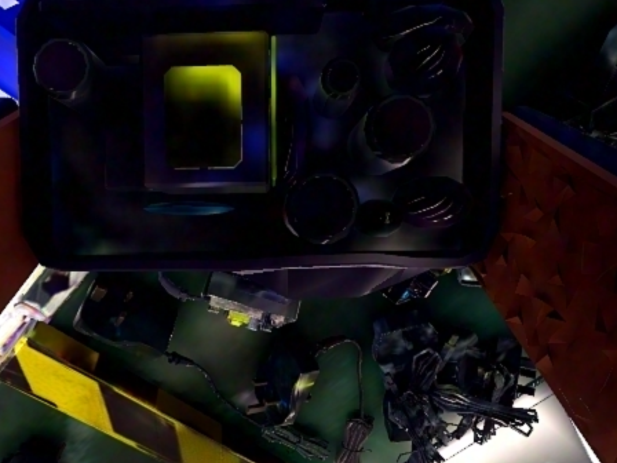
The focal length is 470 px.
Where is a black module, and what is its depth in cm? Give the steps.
Location: (126, 163)
Opposite edges: (19, 143), (501, 129)
Apparent size = sqrt((501 - 19)^2 + (143 - 129)^2) = 482 px
Physical size ≈ 7.4 cm
Distance = focal length * physical size / apparent size = 470 * 7.4 / 482 = 7.2 cm
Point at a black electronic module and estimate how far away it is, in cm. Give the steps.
Location: (123, 305)
Opposite edges: (85, 296), (170, 336)
Apparent size = sqrt((170 - 85)^2 + (336 - 296)^2) = 94 px
Physical size ≈ 7.2 cm
Distance = focal length * physical size / apparent size = 470 * 7.2 / 94 = 36.0 cm
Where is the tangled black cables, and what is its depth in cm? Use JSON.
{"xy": [422, 437], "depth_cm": 42.1}
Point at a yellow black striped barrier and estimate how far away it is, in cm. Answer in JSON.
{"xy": [119, 415], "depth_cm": 42.4}
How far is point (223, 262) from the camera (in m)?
0.073
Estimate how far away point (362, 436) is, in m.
0.478
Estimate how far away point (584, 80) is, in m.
0.321
